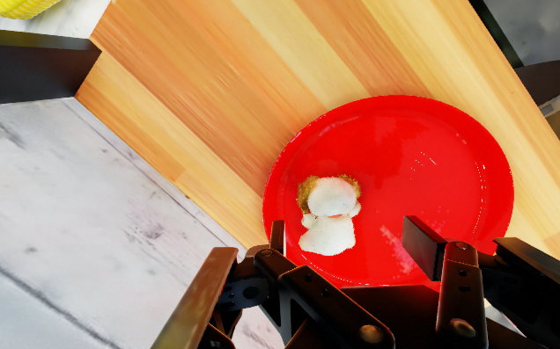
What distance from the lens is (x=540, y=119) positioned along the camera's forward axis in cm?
16.7

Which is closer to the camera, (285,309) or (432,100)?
(285,309)

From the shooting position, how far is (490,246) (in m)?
0.187

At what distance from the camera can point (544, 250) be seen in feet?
0.653

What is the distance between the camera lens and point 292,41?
0.176 m

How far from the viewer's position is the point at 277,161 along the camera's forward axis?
0.187 meters

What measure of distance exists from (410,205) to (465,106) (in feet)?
0.264

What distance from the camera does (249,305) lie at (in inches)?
4.35

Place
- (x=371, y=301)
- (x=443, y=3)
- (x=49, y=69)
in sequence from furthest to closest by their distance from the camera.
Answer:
(x=49, y=69), (x=443, y=3), (x=371, y=301)

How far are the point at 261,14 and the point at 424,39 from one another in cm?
10.8

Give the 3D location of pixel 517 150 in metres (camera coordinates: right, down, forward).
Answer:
(0.172, -0.017, 0.176)

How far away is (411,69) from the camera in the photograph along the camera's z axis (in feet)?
0.556

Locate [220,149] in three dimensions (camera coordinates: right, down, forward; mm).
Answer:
(-48, -21, 213)

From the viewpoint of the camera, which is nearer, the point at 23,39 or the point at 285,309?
the point at 285,309

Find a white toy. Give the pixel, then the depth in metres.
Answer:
[335, 196], 0.170 metres

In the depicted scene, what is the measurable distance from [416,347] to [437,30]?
0.586ft

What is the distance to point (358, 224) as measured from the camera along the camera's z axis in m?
0.212

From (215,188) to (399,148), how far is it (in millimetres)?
154
